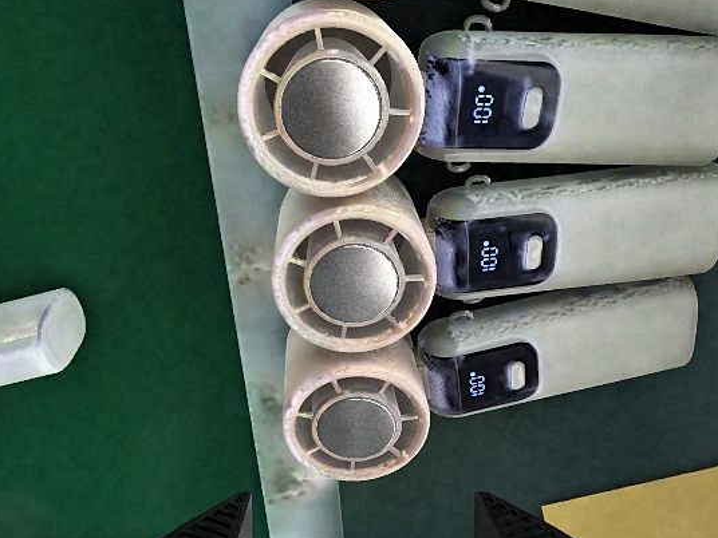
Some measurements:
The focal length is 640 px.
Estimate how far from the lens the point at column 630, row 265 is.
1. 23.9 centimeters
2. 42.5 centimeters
1

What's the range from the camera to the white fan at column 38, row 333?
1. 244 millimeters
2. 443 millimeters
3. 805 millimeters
1

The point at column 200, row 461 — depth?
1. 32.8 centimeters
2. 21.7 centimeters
1

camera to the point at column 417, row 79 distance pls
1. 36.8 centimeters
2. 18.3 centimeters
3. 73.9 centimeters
2

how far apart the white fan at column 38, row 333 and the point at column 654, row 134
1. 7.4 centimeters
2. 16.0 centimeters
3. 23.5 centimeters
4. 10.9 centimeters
3

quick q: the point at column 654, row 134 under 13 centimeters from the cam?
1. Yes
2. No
2

